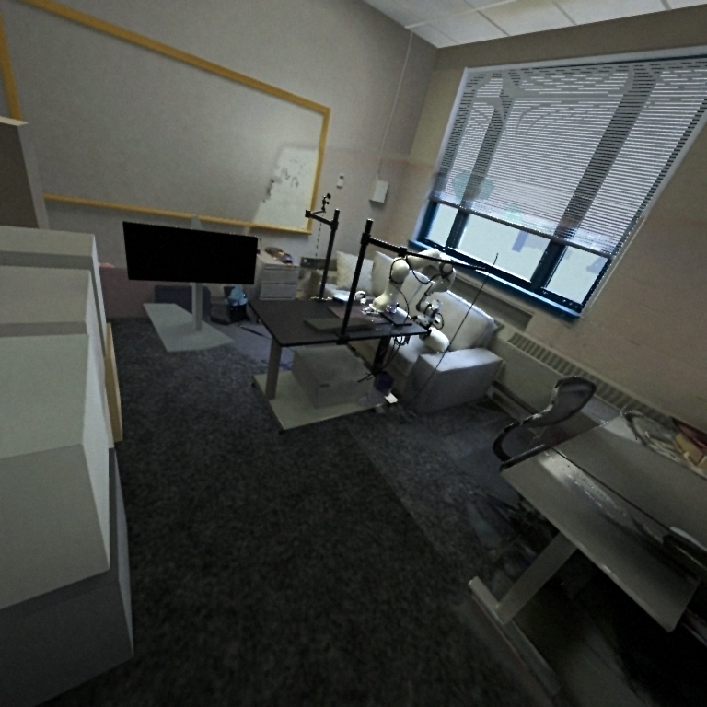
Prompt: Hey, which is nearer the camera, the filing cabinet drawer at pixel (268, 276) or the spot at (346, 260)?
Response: The filing cabinet drawer at pixel (268, 276) is the nearer one.

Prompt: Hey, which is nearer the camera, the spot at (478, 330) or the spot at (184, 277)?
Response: The spot at (184, 277) is the nearer one.

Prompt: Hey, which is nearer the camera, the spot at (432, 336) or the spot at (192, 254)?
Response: The spot at (192, 254) is the nearer one.

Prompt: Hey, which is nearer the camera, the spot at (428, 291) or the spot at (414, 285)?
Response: The spot at (428, 291) is the nearer one.

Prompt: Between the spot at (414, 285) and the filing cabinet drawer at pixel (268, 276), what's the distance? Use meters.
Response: Around 1.57 m, point to point.

